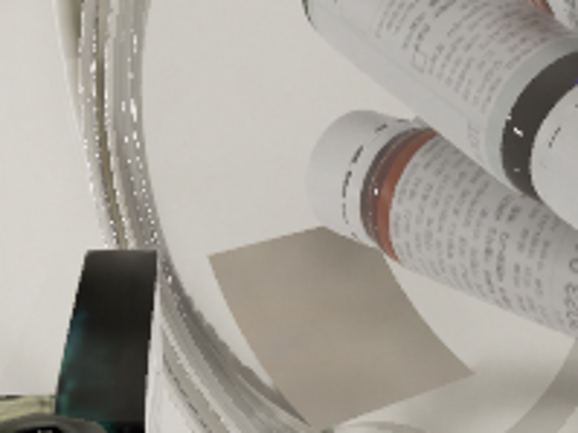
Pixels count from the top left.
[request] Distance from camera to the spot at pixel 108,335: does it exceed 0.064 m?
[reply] yes
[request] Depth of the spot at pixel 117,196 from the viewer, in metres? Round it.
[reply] 0.27 m
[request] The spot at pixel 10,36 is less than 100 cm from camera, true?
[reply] yes
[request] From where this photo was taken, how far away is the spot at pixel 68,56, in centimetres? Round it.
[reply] 41 cm
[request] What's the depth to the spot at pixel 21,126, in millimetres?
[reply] 451 mm
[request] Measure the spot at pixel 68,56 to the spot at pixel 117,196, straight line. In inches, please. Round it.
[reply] 6 in
